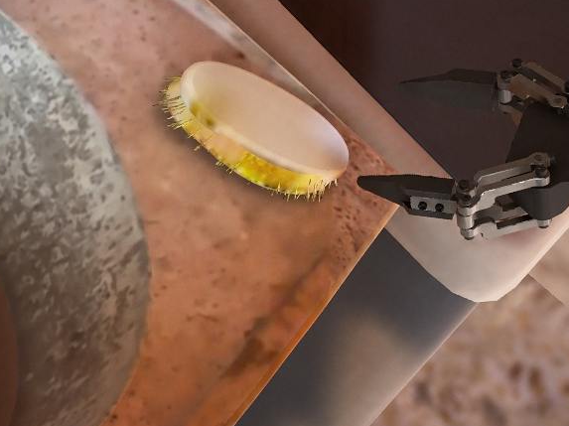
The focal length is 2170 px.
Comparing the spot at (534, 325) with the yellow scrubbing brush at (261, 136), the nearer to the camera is the yellow scrubbing brush at (261, 136).
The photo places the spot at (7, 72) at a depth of 1.33 metres.
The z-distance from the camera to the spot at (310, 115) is 1.34 metres.
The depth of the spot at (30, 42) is 1.32 metres.
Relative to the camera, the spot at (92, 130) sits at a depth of 1.31 metres.
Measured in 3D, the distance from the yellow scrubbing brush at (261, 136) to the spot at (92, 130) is 0.10 metres.
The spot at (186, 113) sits 1.31 metres from the camera.
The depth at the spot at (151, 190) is 1.29 metres.
